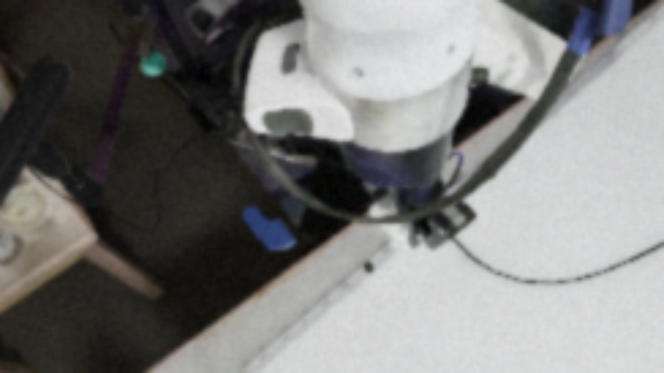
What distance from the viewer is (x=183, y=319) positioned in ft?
4.851

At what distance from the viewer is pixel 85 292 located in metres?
1.572

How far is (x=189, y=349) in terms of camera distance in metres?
0.661

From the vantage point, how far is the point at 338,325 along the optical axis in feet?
2.101

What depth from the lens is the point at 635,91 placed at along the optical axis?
0.760 meters

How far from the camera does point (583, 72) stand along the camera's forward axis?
802 mm

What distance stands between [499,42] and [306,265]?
0.459 meters

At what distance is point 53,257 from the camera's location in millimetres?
1131

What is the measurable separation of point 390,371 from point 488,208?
26.6cm

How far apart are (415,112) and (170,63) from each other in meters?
0.819

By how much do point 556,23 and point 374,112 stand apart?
764mm

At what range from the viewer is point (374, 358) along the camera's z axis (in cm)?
61.4

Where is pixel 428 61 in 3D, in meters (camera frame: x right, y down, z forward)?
(0.044, -0.055, 0.236)

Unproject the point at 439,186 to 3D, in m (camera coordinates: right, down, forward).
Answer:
(0.076, 0.002, 0.352)

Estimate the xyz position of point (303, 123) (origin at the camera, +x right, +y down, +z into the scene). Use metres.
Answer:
(-0.016, -0.034, 0.290)

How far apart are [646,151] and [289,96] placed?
2.071 feet

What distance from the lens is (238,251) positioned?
5.154 feet

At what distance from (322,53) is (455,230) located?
163mm
